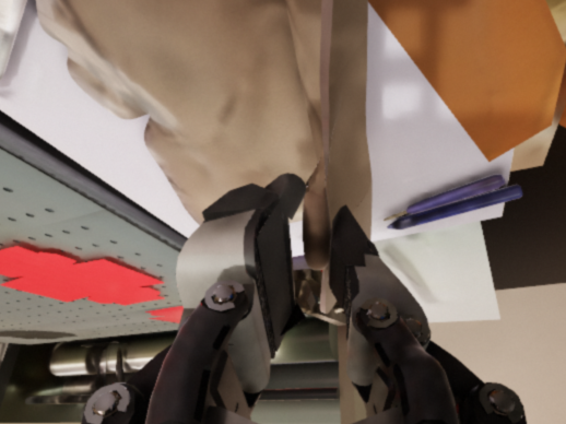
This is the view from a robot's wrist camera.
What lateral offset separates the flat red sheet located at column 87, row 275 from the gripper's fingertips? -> My estimate is 27.9 cm to the left.
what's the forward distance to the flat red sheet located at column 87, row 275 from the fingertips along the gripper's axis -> 17.5 cm from the fingertips.
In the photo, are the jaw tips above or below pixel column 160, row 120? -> In the photo, the jaw tips are below pixel column 160, row 120.
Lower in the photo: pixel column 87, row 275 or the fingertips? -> In the photo, pixel column 87, row 275 appears lower than the fingertips.
